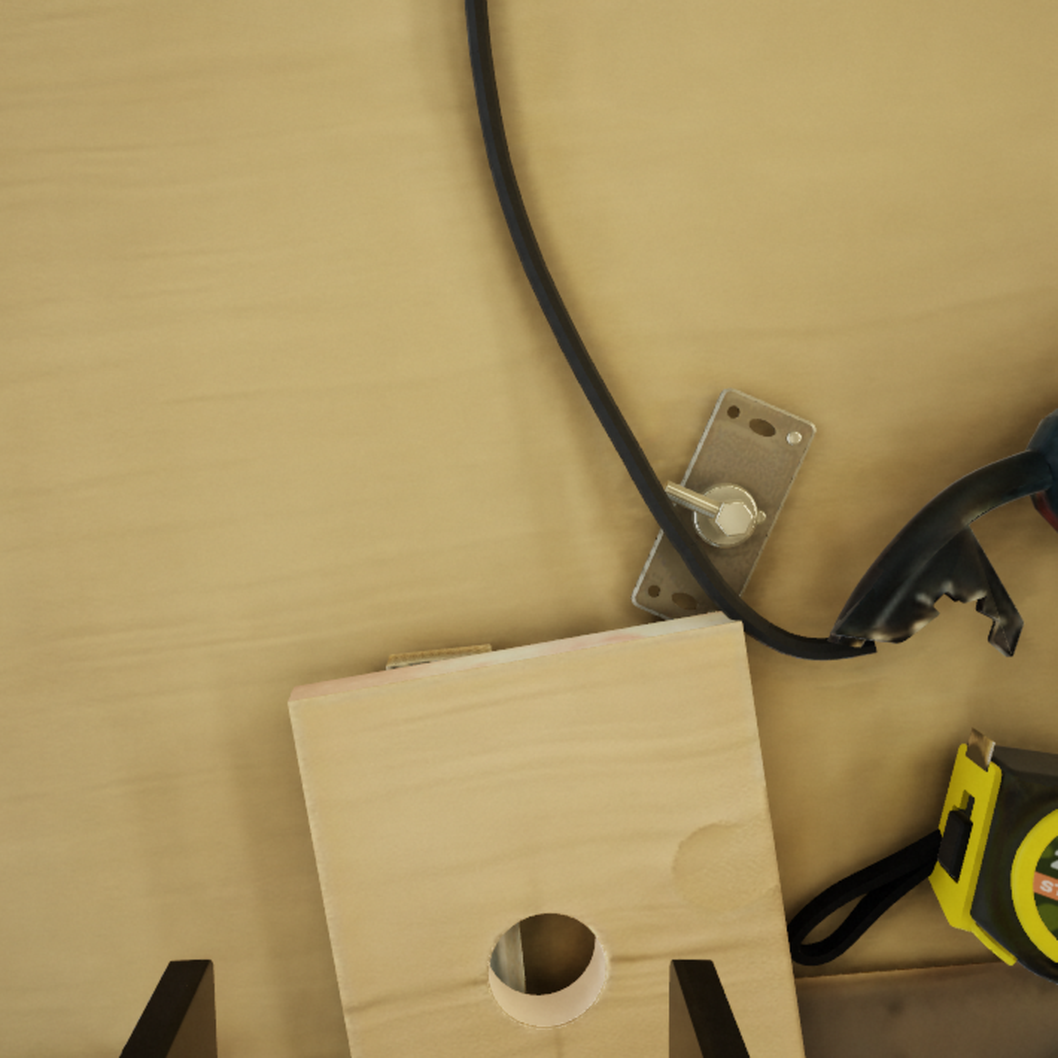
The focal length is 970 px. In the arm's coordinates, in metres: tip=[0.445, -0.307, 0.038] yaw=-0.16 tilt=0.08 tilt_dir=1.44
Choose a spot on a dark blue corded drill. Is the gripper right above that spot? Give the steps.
Dark blue corded drill: pixel (902, 610)
Where the gripper would land: (463, 744)
Offset right in the image ≈ 0.130 m
Offset up in the image ≈ 0.043 m
Image right, in the arm's axes = (cos(yaw), sin(yaw)) = (cos(-0.16), sin(-0.16)) = (0.987, -0.159)
Image up, in the arm's axes = (-sin(yaw), cos(yaw)) = (0.159, 0.987)
Move = offset right * image right + offset up * image up = 0.130 * (0.987, -0.159) + 0.043 * (0.159, 0.987) = (0.135, 0.022) m
Target = tip + move = (0.445, -0.307) + (0.135, 0.022) = (0.580, -0.285) m
Length of the move = sqrt(0.135^2 + 0.022^2) = 0.137 m
Lined up (within 0.02 m)? 0.137 >= 0.02, so no
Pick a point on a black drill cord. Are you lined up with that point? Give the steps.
Black drill cord: pixel (543, 289)
Where the gripper would land: (463, 744)
Offset right in the image ≈ 0.026 m
Offset up in the image ≈ 0.142 m
Image right, in the arm's axes = (cos(yaw), sin(yaw)) = (cos(-0.16), sin(-0.16)) = (0.987, -0.159)
Image up, in the arm's axes = (-sin(yaw), cos(yaw)) = (0.159, 0.987)
Move = offset right * image right + offset up * image up = 0.026 * (0.987, -0.159) + 0.142 * (0.159, 0.987) = (0.048, 0.136) m
Target = tip + move = (0.445, -0.307) + (0.048, 0.136) = (0.493, -0.171) m
Length of the move = sqrt(0.048^2 + 0.136^2) = 0.144 m
Lined up (within 0.02 m)? 0.144 >= 0.02, so no
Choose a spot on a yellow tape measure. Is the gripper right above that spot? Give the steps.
Yellow tape measure: pixel (1017, 897)
Where the gripper would land: (463, 744)
Offset right in the image ≈ 0.166 m
Offset up in the image ≈ -0.043 m
Image right, in the arm's axes = (cos(yaw), sin(yaw)) = (cos(-0.16), sin(-0.16)) = (0.987, -0.159)
Image up, in the arm's axes = (-sin(yaw), cos(yaw)) = (0.159, 0.987)
Move = offset right * image right + offset up * image up = 0.166 * (0.987, -0.159) + (-0.043) * (0.159, 0.987) = (0.157, -0.069) m
Target = tip + move = (0.445, -0.307) + (0.157, -0.069) = (0.602, -0.376) m
Length of the move = sqrt(0.157^2 + (-0.069)^2) = 0.171 m
Lined up (within 0.02 m)? 0.171 >= 0.02, so no
